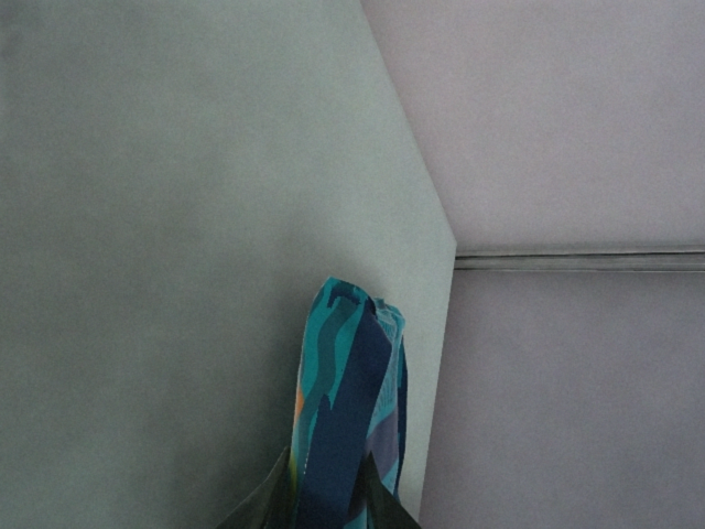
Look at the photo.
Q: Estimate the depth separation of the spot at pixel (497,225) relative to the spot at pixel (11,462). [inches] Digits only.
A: 15.8
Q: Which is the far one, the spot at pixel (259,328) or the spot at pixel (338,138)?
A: spot at pixel (338,138)
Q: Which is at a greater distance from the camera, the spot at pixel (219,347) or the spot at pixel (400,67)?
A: spot at pixel (400,67)
